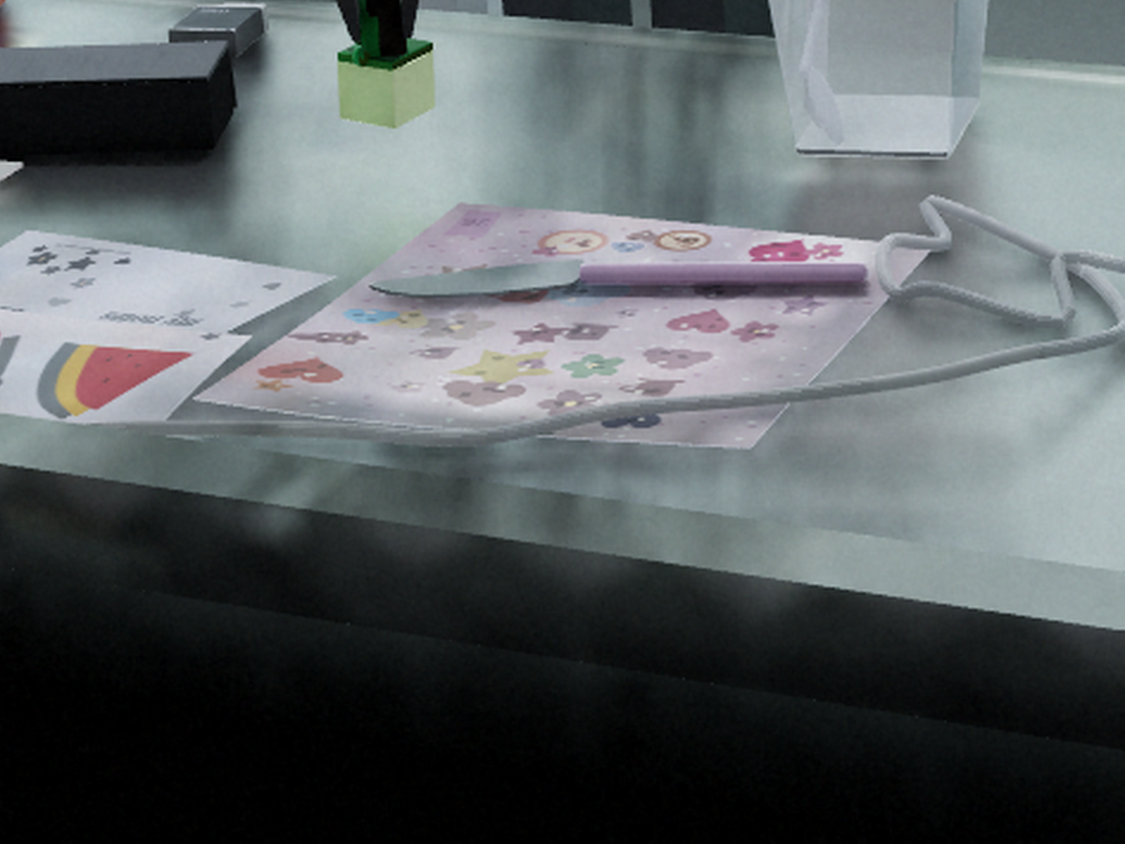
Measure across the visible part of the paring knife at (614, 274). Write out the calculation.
Actual span: about 18.9 cm
Edges: (369, 283), (865, 265)
Span in pixels = sqrt((865 - 369)^2 + (283 - 265)^2) = 496 px
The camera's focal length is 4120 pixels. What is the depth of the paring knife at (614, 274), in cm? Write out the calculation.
Distance = focal length * actual span / span in pixels = 4120 * 18.9 / 496 = 157.0 cm
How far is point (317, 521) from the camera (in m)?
1.298
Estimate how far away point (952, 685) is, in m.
1.204
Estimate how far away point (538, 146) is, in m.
1.734
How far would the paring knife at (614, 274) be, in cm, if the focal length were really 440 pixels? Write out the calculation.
Distance = focal length * actual span / span in pixels = 440 * 18.9 / 496 = 16.8 cm
